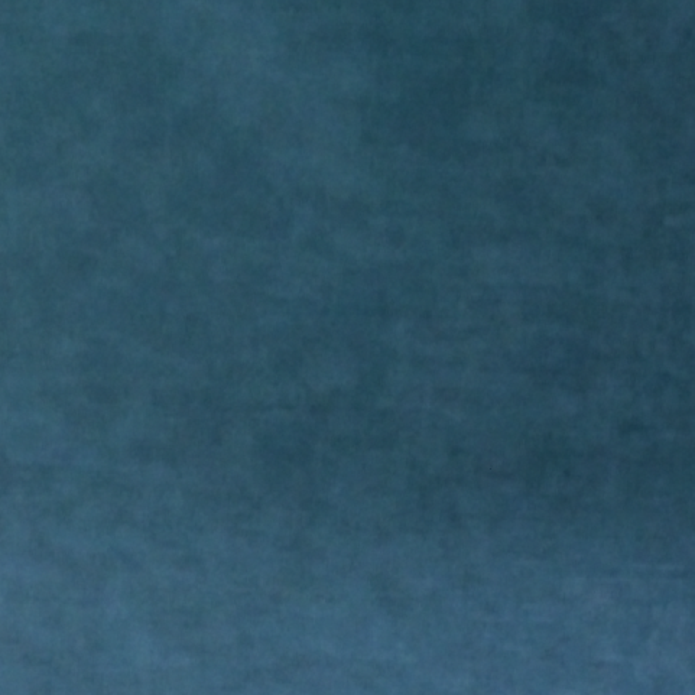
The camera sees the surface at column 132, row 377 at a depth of 33.4 cm.
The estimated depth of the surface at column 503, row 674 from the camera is 34.6 cm.
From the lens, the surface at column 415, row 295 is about 33.5 cm away.
